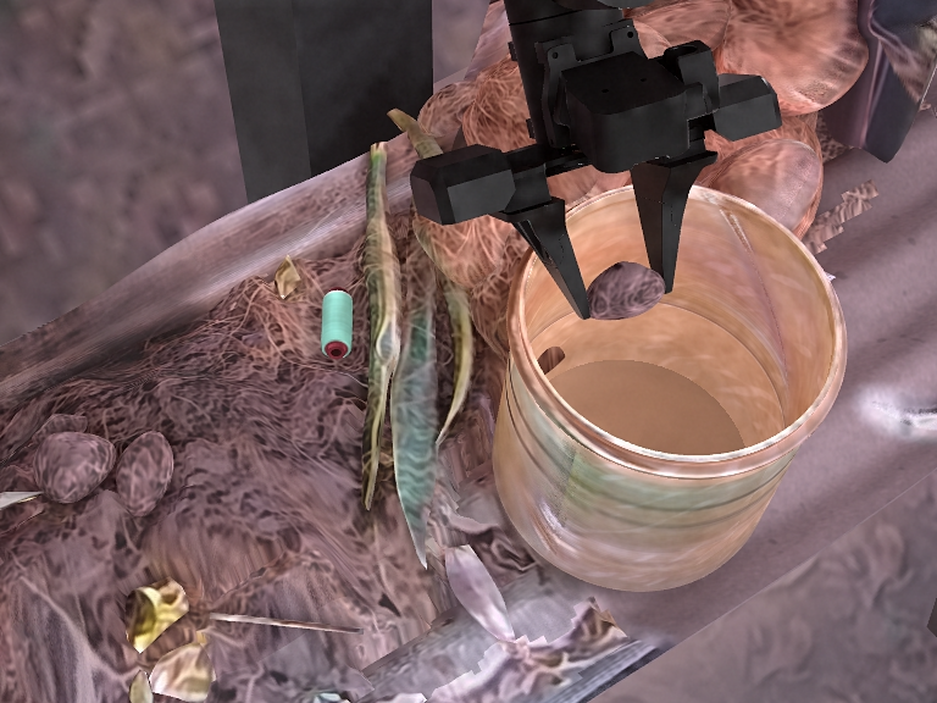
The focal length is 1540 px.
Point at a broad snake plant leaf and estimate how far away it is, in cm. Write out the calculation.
Pixel: (422, 436)
Opposite edges: (391, 382), (437, 382)
Size in the image = 437 - 391 = 46 px
True size ≈ 3.0 cm
Distance from the camera = focal length · true size / size in the image = 1540 · 3.0 / 46 = 100.4 cm
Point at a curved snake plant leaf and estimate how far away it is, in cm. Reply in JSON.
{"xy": [460, 331], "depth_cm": 100.2}
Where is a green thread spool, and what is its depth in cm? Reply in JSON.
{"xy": [331, 306], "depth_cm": 101.4}
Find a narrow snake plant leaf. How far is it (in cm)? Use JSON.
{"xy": [378, 217], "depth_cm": 106.6}
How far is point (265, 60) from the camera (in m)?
1.350
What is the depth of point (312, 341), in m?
1.020
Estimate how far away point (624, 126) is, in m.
0.705
